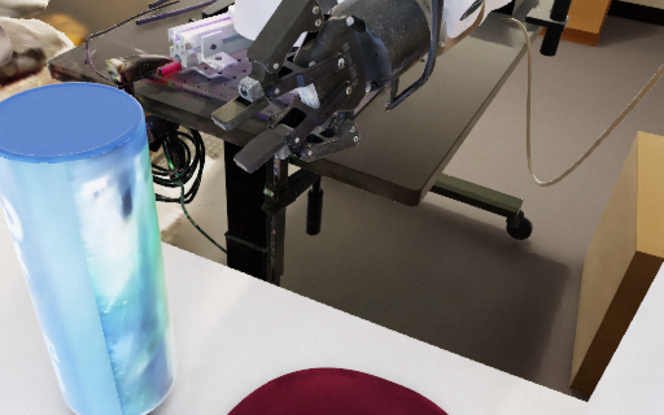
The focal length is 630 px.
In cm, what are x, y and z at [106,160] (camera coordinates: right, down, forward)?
(-10.6, -2.2, 29.9)

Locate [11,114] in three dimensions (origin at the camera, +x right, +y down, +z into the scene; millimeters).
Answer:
(-160, -46, 315)

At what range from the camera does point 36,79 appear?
146.7cm

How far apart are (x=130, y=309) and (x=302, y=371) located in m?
0.150

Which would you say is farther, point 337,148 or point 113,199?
point 337,148

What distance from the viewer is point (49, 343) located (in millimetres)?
375

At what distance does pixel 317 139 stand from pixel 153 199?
0.195 m

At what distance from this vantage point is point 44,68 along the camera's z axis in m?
1.501

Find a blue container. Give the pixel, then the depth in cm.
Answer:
(91, 292), 33.8 cm

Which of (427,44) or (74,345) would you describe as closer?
(74,345)

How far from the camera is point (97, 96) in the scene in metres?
0.334

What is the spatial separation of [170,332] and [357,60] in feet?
0.803

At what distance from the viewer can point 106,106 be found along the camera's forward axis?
0.327m

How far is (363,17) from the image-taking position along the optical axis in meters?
0.467

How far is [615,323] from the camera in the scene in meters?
1.278

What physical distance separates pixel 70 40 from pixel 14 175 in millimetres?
1625

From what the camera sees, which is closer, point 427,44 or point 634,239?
point 427,44

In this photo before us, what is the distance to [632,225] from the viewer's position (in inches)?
50.07
